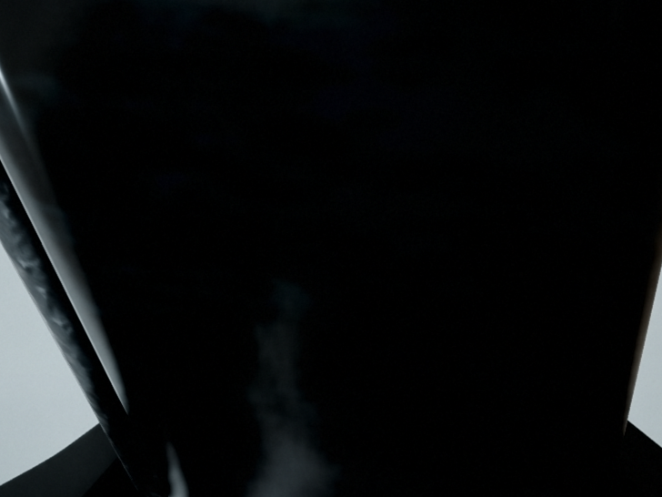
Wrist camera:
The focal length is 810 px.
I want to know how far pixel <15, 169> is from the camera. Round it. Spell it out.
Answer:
Four centimetres
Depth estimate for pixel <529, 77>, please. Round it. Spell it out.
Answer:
Three centimetres
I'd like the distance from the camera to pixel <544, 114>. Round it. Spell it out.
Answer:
Three centimetres
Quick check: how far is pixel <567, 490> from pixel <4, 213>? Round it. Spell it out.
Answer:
Four centimetres
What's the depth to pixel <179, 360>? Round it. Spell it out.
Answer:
Five centimetres
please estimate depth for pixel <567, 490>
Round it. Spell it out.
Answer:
Five centimetres
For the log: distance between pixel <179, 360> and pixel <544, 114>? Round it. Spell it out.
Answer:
Three centimetres
